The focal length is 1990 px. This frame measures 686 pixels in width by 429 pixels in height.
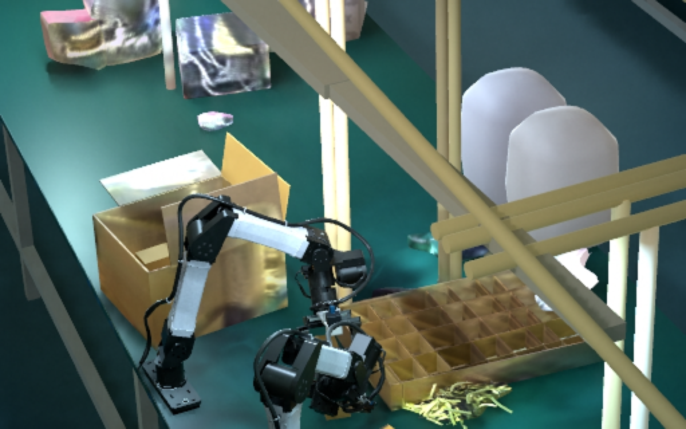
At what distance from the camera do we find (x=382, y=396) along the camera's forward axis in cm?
435.2

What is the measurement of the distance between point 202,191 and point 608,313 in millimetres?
2128

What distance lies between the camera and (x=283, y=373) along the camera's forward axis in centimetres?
372.3

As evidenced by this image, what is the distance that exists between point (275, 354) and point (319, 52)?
0.59m

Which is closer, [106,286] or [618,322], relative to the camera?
[618,322]

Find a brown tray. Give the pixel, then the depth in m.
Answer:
[551,361], 4.404 m

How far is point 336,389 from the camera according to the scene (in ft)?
13.20

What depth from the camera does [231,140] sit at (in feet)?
15.60

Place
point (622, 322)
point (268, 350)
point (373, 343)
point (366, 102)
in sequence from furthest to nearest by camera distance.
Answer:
point (373, 343), point (268, 350), point (366, 102), point (622, 322)

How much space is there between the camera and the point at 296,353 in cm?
378.2

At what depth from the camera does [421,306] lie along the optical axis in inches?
182.94

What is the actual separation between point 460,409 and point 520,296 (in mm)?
438

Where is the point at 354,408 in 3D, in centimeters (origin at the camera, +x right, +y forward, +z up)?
(2.3, 410.0, -39.9)

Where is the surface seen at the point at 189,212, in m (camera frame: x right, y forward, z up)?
(-0.342, 4.426, 0.004)

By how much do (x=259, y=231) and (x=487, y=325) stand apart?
2.003 feet

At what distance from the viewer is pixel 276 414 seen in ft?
12.29

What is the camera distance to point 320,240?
426.0 cm

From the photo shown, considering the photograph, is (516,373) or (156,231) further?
(156,231)
